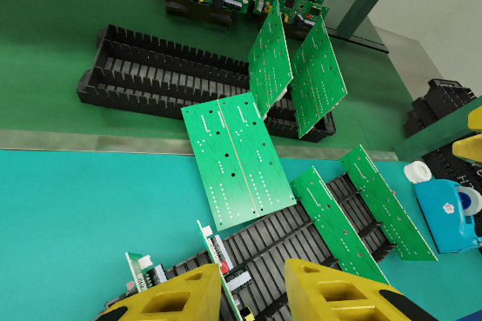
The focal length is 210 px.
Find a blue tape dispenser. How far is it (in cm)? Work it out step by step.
Position in the image: (452, 229)
Edge pixels: (444, 179), (462, 251)
Apparent size = √((462 − 444)² + (251 − 179)²) = 74 px
Actual size ≈ 13.5 cm
Distance from the camera = focal length × actual size / apparent size = 210 × 13.5 / 74 = 38.3 cm
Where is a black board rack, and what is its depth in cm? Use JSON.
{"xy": [159, 90], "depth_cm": 34.5}
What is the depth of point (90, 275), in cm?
22.7
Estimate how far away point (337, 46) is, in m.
0.657
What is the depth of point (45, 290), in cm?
21.1
